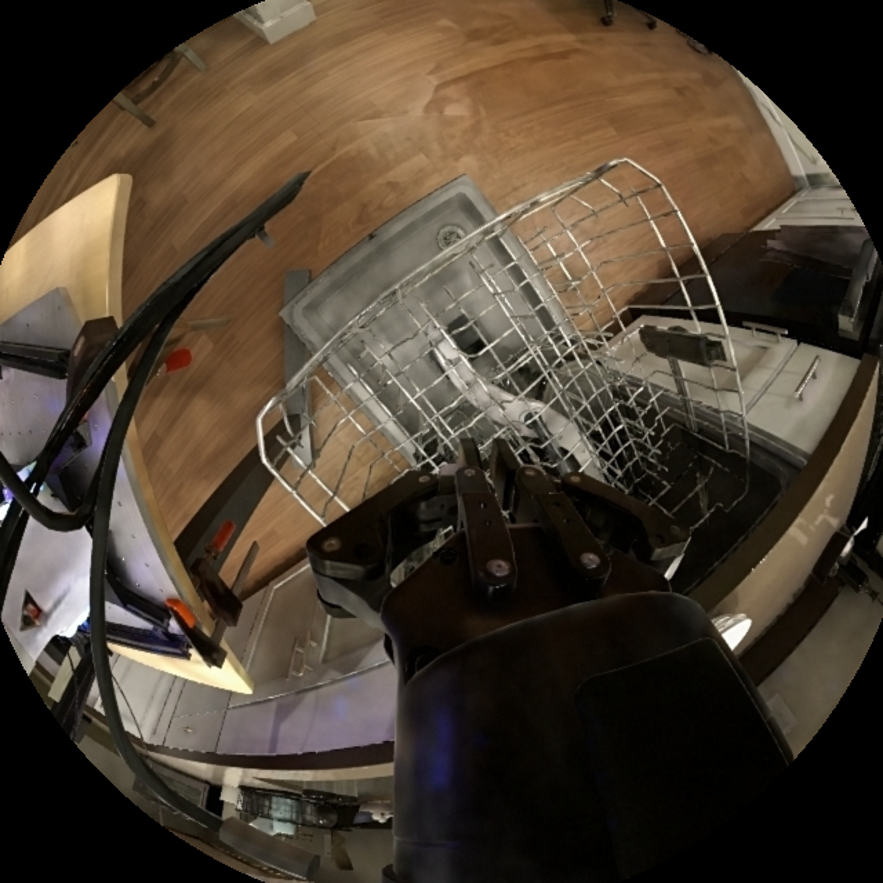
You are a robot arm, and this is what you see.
Distance from the claw tips to the point at (130, 439) is estimated at 0.303 meters.
In gripper coordinates, the offset from the fingertips to the point at (685, 351) is 0.338 meters to the right, 0.050 meters up and 0.216 meters forward.
For the fingers to line up with the point at (162, 369), the hand should shift 0.329 meters to the left.
The TCP, moving up or down in the tool frame to center on the point at (162, 369), needs to go 0.045 meters up.
Looking down the gripper's axis, the fingertips are behind the point at (162, 369) by 0.134 meters.
